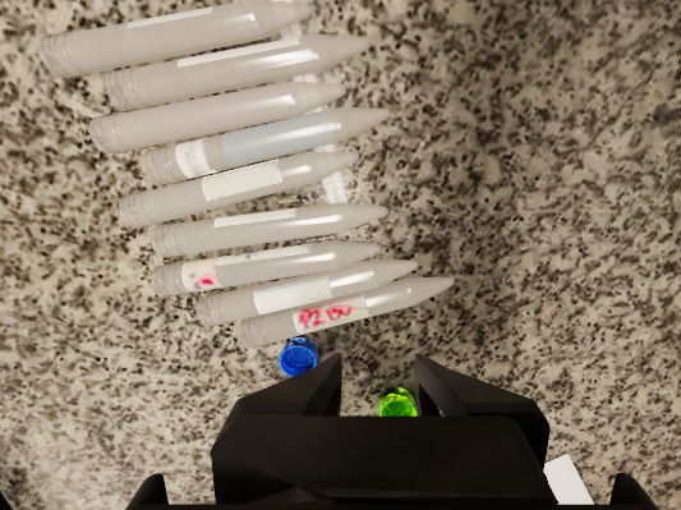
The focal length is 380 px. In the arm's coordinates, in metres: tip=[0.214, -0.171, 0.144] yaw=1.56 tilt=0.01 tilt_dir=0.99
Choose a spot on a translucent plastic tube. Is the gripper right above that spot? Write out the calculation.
Translucent plastic tube: pixel (72, 50)
Where the gripper would land: (375, 315)
Offset right in the image ≈ -0.131 m
Offset up in the image ≈ 0.135 m
Image right, in the arm's axes = (cos(yaw), sin(yaw)) = (cos(1.56), sin(1.56)) = (0.011, 1.000)
Image up, in the arm's axes = (-sin(yaw), cos(yaw)) = (-1.000, 0.011)
Move = offset right * image right + offset up * image up = -0.131 * (0.011, 1.000) + 0.135 * (-1.000, 0.011) = (-0.136, -0.130) m
Goal = tip + move = (0.214, -0.171) + (-0.136, -0.130) = (0.078, -0.301) m
Distance to move = sqrt((-0.136)^2 + (-0.130)^2) = 0.188 m
Lined up (within 0.02 m)? 0.188 >= 0.02, so no
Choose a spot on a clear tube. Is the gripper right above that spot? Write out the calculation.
Clear tube: pixel (178, 161)
Where the gripper would land: (375, 315)
Offset right in the image ≈ -0.093 m
Offset up in the image ≈ 0.087 m
Image right, in the arm's axes = (cos(yaw), sin(yaw)) = (cos(1.56), sin(1.56)) = (0.011, 1.000)
Image up, in the arm's axes = (-sin(yaw), cos(yaw)) = (-1.000, 0.011)
Move = offset right * image right + offset up * image up = -0.093 * (0.011, 1.000) + 0.087 * (-1.000, 0.011) = (-0.088, -0.092) m
Goal = tip + move = (0.214, -0.171) + (-0.088, -0.092) = (0.126, -0.263) m
Distance to move = sqrt((-0.088)^2 + (-0.092)^2) = 0.127 m
Lined up (within 0.02 m)? 0.127 >= 0.02, so no
